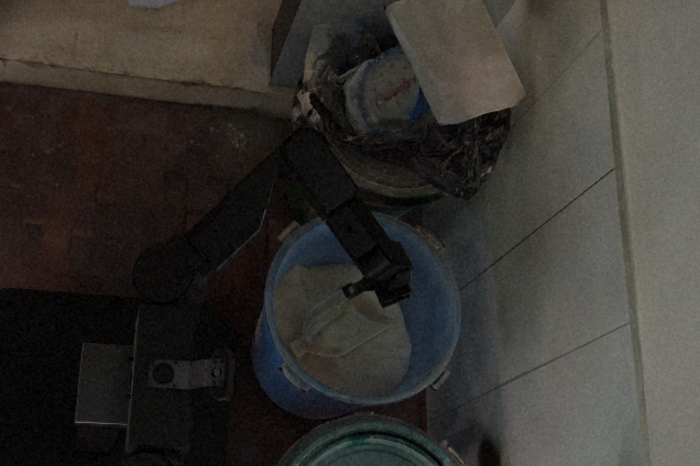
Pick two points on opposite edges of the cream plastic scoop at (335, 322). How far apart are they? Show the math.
True size ≈ 14.2 cm
Edges: (322, 301), (352, 349)
Size in pixels = √((352 - 322)² + (349 - 301)²) = 57 px
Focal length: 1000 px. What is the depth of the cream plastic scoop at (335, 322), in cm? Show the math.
Distance from the camera = focal length · true size / size in pixels = 1000 · 14.2 / 57 = 249.1 cm
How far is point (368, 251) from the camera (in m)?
2.00
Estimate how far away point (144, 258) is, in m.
1.92
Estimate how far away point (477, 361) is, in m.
2.46
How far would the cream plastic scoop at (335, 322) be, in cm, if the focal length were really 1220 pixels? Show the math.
Distance from the camera = focal length · true size / size in pixels = 1220 · 14.2 / 57 = 303.9 cm
